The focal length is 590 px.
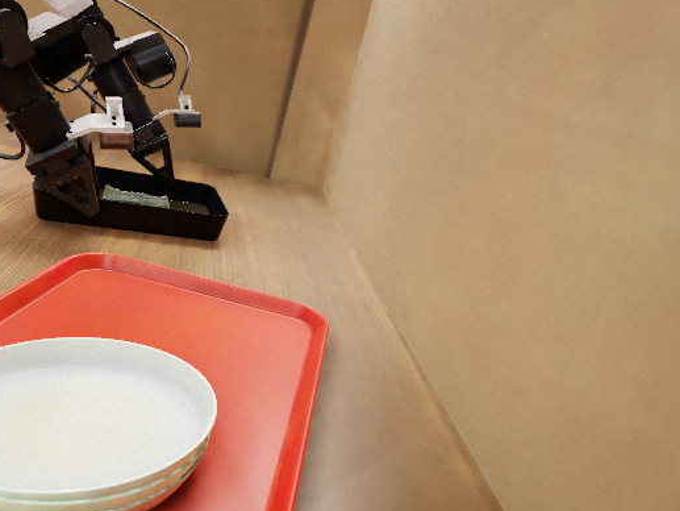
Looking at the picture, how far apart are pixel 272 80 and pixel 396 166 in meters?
0.579

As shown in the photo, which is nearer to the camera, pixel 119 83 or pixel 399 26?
pixel 119 83

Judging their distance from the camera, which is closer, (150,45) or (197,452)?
(197,452)

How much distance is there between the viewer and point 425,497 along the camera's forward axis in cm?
43.9

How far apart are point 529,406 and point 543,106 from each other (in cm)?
25.3

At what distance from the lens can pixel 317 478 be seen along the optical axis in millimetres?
427

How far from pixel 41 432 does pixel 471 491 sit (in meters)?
0.317

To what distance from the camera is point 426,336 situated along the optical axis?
0.652 m

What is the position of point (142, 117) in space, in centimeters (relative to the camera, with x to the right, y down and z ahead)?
(-31.5, -21.9, 93.5)

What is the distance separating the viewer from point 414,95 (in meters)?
0.861

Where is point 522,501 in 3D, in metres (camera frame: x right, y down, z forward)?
(0.134, 0.180, 0.429)

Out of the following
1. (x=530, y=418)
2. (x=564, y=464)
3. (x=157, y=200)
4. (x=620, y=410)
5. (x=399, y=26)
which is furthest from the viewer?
(x=399, y=26)

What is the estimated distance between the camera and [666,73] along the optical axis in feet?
1.245

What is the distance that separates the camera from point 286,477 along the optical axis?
0.401m

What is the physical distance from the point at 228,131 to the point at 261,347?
34.48 inches

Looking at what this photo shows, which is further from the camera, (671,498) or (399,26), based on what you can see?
(399,26)

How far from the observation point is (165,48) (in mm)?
938

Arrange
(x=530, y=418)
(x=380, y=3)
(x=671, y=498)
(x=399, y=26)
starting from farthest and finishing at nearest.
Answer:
1. (x=380, y=3)
2. (x=399, y=26)
3. (x=530, y=418)
4. (x=671, y=498)

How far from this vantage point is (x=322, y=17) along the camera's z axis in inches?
51.15

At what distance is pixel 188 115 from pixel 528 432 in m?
0.738

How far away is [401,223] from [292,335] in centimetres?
25.5

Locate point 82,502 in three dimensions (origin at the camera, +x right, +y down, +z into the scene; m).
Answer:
(-0.137, 0.131, 0.303)

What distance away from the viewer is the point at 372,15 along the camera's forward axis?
1.255 metres
